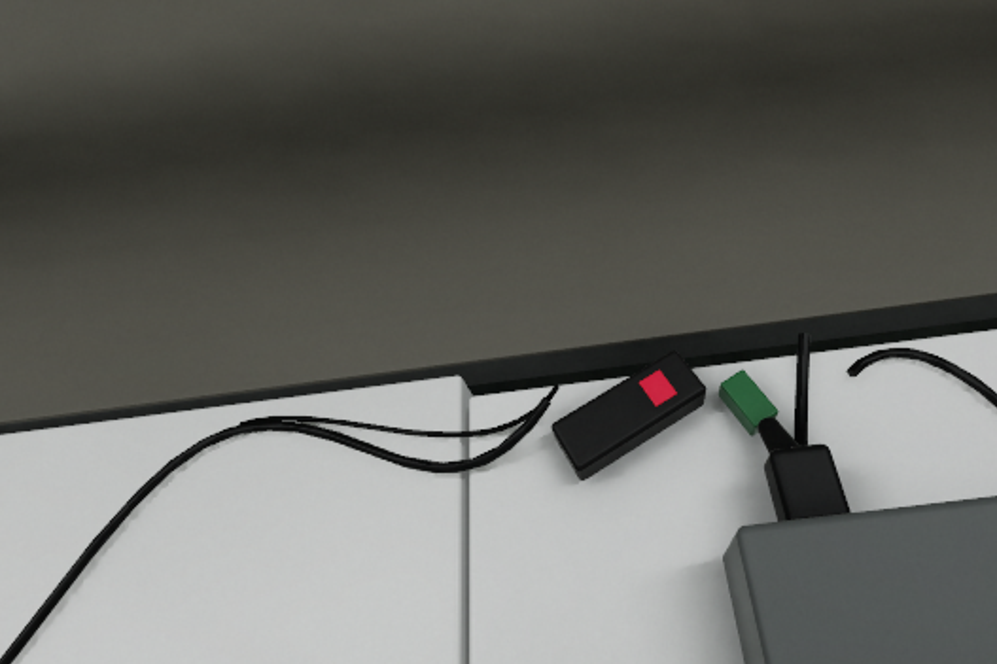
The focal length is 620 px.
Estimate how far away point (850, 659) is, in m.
0.167
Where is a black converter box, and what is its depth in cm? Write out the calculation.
Position in the image: (604, 432)
Edge pixels: (564, 455), (694, 372)
Span in the image = sqrt((694 - 564)**2 + (455 - 372)**2) = 154 px
Actual span ~ 6.1 cm
Depth = focal length * actual span / span in the image = 620 * 6.1 / 154 = 24.6 cm
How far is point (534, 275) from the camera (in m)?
0.298
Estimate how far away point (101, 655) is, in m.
0.232
